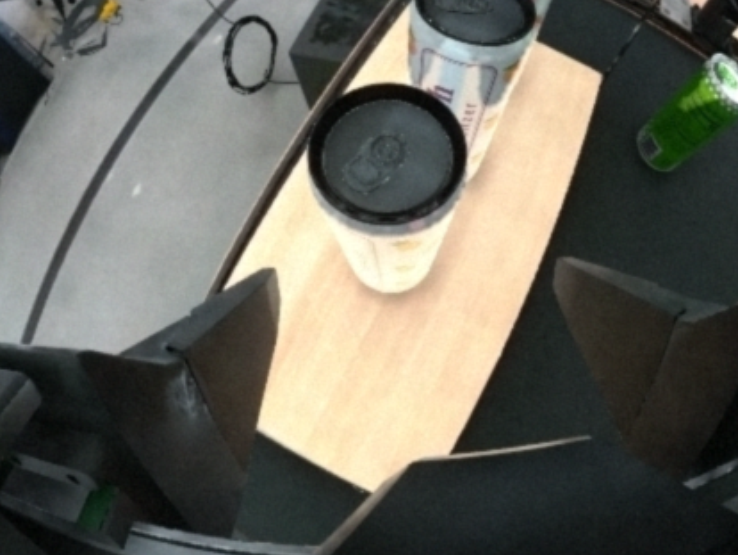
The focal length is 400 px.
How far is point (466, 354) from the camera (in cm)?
26.4
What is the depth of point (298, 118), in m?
1.310
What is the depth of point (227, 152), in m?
1.287
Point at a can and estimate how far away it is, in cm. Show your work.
Pixel: (385, 181)
Edge pixels: (324, 217), (466, 145)
Span in pixels = sqrt((466 - 324)**2 + (217 - 145)**2) = 159 px
Physical span ~ 5.4 cm
Depth = focal length * physical span / span in pixels = 400 * 5.4 / 159 = 13.6 cm
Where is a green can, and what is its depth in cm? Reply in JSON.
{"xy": [696, 120], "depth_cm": 25.5}
